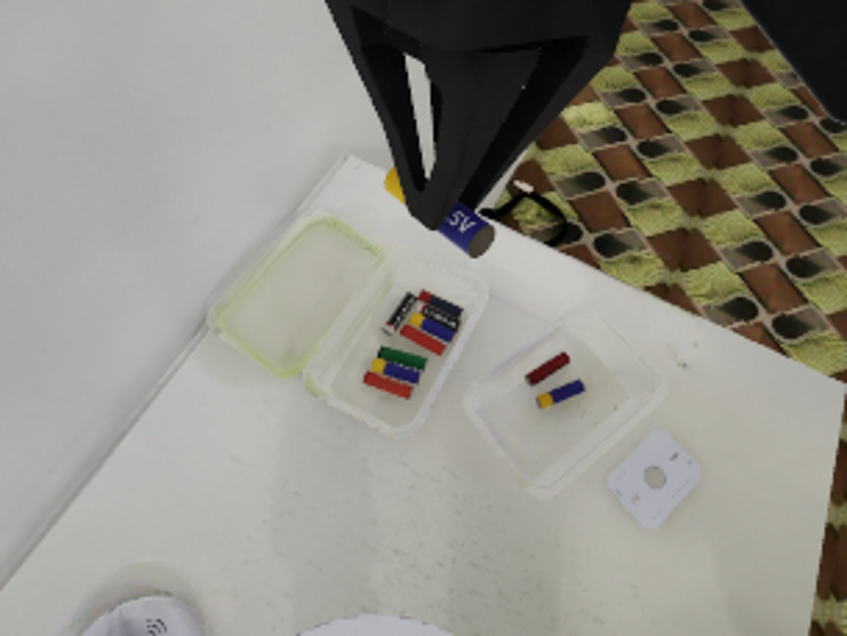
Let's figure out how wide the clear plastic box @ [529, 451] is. About 4.6in
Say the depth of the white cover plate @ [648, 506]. About 18.3in
